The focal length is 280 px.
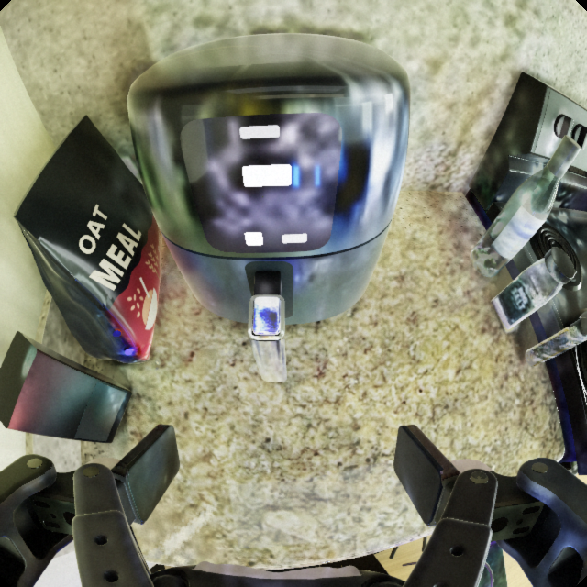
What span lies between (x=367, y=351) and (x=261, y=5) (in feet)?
1.603

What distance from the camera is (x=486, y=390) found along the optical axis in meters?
0.342

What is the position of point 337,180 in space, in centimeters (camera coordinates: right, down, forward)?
(3.1, -7.8, 18.2)

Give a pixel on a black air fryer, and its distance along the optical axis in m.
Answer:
(293,161), 0.166 m

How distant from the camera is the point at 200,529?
25.7 cm

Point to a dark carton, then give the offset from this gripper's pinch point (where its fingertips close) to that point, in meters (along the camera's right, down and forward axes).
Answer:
(83, 397), offset (-0.228, 0.053, 0.125)

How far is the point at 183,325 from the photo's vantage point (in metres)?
0.397

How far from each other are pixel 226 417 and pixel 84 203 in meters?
0.324

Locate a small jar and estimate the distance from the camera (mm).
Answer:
(565, 344), 272 mm

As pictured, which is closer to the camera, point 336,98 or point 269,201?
point 336,98

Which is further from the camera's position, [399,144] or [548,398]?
[548,398]

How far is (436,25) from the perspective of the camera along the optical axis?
23.2 centimetres

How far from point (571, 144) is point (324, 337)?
17.62 inches

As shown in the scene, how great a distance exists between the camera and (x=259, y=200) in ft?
0.621

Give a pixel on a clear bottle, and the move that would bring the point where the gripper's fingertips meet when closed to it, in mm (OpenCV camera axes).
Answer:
(516, 215), offset (339, -179, 210)

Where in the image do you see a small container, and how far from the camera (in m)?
(526, 298), 0.330 m

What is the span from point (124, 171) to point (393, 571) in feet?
5.509

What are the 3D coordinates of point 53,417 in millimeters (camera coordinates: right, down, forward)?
(-242, 125, 190)

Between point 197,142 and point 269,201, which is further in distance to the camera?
point 269,201

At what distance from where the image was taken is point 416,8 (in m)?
0.213

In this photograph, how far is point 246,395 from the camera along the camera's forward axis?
1.147 feet

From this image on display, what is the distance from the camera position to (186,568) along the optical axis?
1.21 inches
